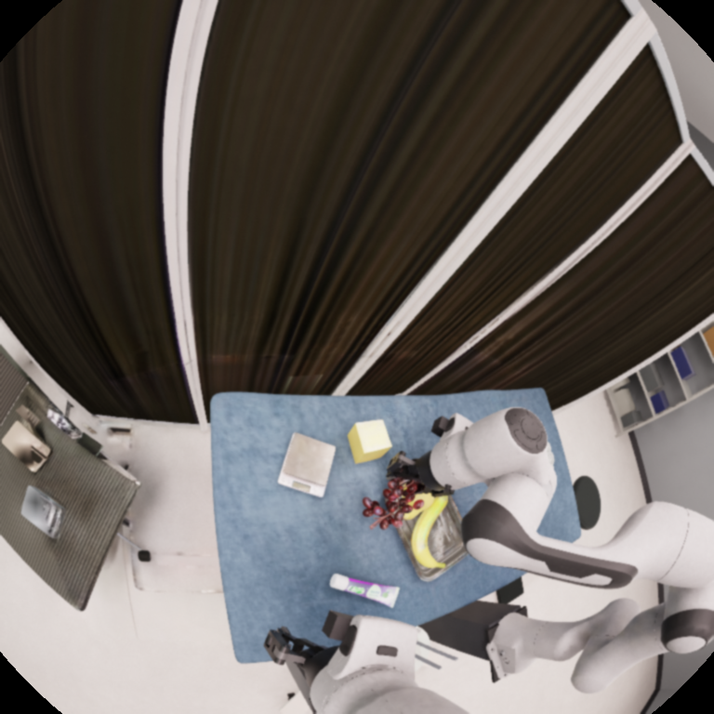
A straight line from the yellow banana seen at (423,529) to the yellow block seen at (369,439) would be 0.257 meters long.
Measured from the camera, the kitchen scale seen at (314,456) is 0.679 meters away.
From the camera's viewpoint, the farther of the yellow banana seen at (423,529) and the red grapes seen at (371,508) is the yellow banana.
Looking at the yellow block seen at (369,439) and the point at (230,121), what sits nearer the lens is the point at (230,121).
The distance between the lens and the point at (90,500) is 0.620 meters.
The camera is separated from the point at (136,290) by 0.483 meters.
